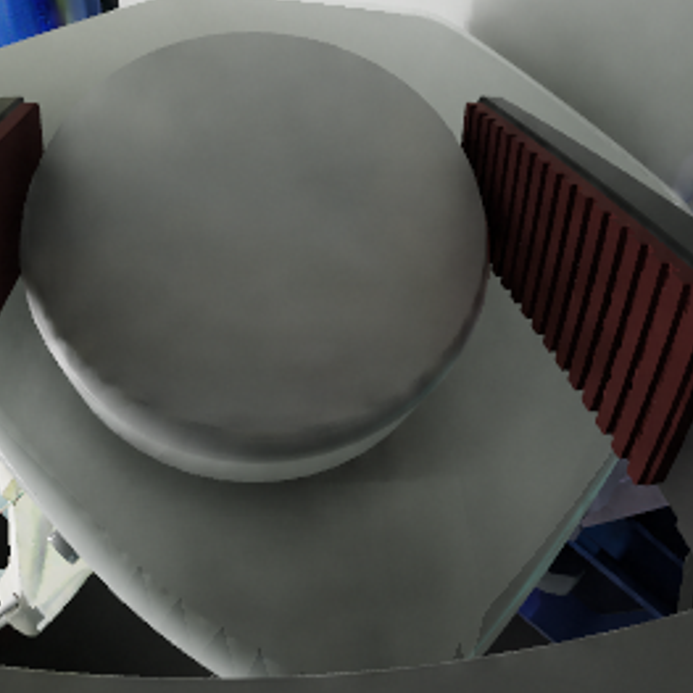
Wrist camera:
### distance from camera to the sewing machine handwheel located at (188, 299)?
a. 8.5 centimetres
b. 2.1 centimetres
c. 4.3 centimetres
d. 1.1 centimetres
a. 8.5 centimetres

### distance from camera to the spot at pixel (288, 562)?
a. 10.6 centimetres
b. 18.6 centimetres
a. 10.6 centimetres

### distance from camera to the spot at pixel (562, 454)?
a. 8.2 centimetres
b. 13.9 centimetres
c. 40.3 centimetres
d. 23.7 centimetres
b. 13.9 centimetres

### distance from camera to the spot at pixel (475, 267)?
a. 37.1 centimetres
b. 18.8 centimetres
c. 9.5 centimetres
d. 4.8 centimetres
c. 9.5 centimetres

